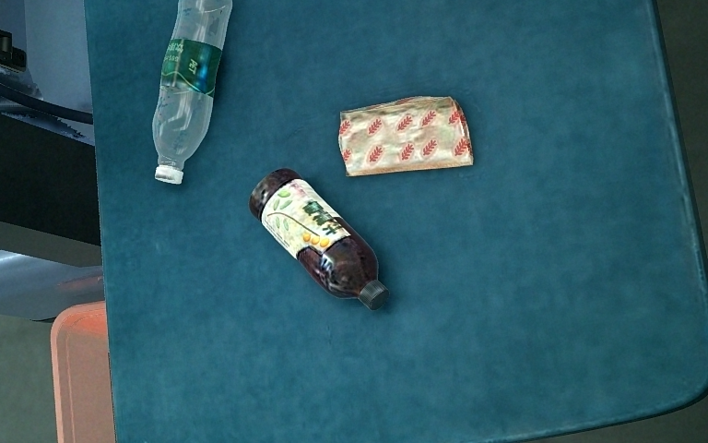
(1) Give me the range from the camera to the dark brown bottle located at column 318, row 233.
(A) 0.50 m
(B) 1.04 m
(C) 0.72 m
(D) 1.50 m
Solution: D
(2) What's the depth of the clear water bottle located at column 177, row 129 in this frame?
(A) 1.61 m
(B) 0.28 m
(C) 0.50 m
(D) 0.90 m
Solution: A
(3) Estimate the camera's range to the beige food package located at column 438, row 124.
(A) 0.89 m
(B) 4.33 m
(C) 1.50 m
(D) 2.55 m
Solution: C
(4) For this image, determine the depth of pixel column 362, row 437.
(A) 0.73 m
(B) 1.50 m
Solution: B
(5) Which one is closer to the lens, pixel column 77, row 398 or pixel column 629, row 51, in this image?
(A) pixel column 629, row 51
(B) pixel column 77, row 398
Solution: A
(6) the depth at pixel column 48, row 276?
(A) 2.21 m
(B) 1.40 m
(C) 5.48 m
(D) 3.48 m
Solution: A
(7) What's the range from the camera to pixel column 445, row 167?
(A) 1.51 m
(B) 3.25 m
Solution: A
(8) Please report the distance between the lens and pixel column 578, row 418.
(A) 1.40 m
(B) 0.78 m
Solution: A
